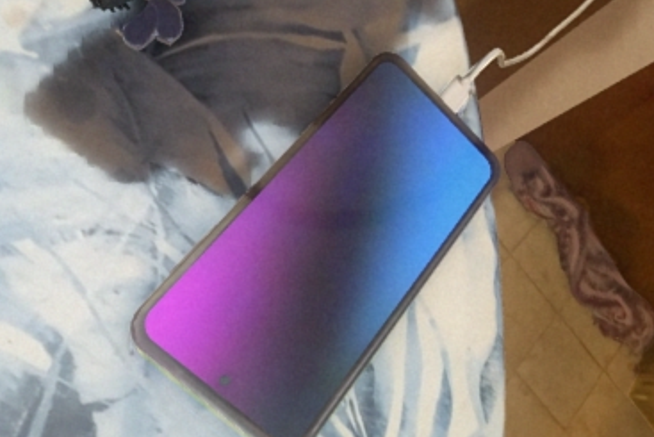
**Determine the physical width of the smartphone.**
77 mm

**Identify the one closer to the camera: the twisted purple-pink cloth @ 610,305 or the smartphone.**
The smartphone

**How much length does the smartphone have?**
159 mm

